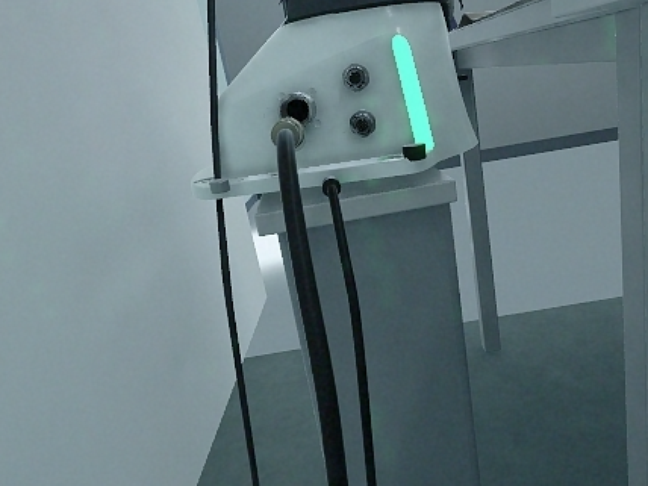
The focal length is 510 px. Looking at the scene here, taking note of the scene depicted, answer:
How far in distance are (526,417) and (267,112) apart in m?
0.914

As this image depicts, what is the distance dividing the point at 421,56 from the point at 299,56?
8.1 cm

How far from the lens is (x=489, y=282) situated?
119.0 centimetres

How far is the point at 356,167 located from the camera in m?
0.322

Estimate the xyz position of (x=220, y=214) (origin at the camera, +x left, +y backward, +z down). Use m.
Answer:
(0.070, -0.357, -0.021)

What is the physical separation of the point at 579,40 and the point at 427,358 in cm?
34.5

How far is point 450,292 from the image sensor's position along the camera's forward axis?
37.4cm

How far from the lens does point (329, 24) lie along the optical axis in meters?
0.326

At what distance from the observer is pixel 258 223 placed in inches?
13.17

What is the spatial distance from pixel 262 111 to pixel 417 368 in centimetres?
22.2

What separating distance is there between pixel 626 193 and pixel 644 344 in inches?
5.37

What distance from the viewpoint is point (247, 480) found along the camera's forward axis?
102.2 centimetres

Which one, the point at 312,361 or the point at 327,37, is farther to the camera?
the point at 327,37

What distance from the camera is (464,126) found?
1.184 feet

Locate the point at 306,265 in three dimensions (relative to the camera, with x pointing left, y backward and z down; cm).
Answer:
(0.7, -22.9, 0.9)

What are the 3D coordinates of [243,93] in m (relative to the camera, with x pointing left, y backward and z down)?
(0.053, -0.341, -0.101)

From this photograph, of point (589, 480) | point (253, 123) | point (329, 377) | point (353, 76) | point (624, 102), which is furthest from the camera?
point (589, 480)

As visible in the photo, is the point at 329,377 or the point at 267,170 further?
the point at 267,170

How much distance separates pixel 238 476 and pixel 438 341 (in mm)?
795

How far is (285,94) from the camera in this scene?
0.336m

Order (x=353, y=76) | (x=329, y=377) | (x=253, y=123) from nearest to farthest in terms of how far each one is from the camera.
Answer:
1. (x=329, y=377)
2. (x=353, y=76)
3. (x=253, y=123)

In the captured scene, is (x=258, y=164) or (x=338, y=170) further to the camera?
(x=258, y=164)

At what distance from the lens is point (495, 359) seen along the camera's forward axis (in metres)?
1.215
